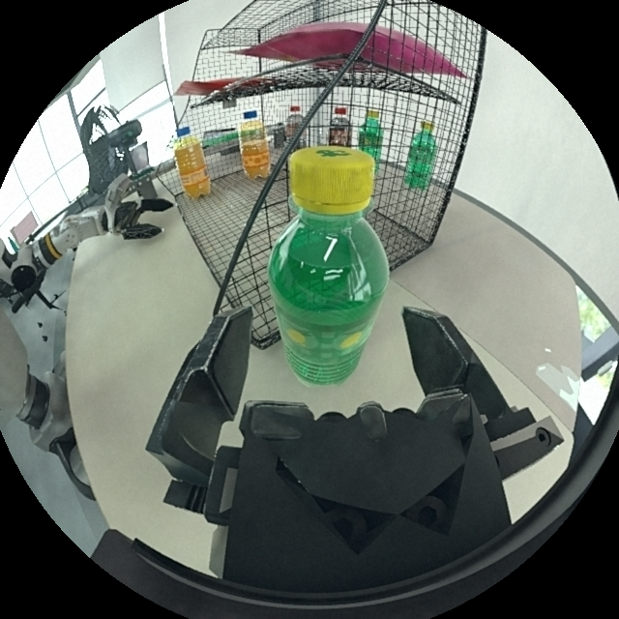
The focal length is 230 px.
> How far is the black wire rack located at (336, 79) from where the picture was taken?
2.7 inches
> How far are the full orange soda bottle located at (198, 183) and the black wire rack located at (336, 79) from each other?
16.7 inches
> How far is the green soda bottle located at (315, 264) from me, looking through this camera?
3.2 inches
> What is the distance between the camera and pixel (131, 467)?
4.9 inches
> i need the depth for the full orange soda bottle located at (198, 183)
15.1 inches
